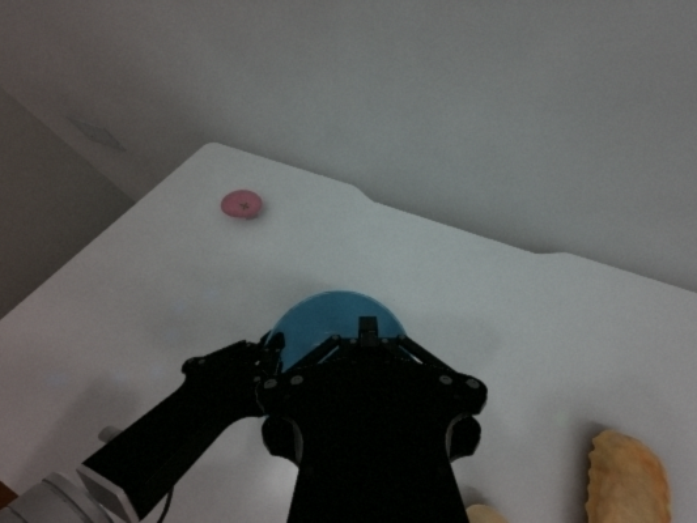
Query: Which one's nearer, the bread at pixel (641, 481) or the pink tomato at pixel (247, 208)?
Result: That would be the bread.
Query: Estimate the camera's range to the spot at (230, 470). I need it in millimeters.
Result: Looks like 296 millimeters.
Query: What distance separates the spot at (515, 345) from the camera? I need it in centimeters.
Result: Roughly 33.9 centimeters.
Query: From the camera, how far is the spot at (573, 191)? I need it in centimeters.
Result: 33.7 centimeters, roughly.
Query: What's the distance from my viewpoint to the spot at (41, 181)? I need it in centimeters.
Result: 108.8 centimeters from the camera.
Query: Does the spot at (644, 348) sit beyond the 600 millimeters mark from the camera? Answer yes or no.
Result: No
